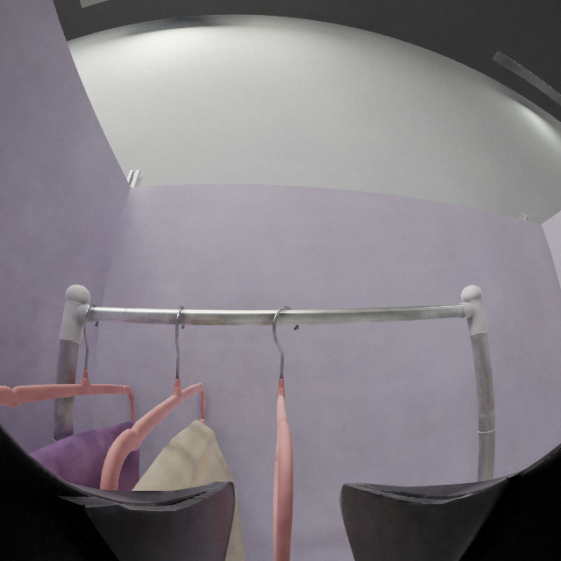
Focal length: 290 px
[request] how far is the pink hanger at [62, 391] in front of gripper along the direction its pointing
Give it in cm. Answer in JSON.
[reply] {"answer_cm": 9.8}
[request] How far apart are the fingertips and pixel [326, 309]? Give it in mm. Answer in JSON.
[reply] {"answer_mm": 212}
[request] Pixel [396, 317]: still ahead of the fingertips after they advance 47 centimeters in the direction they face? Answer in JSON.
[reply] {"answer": false}
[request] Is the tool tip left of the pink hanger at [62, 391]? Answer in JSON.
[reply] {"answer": false}
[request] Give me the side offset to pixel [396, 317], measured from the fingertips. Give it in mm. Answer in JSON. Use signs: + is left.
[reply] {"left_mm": -122}
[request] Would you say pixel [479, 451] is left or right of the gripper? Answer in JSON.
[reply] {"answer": "right"}
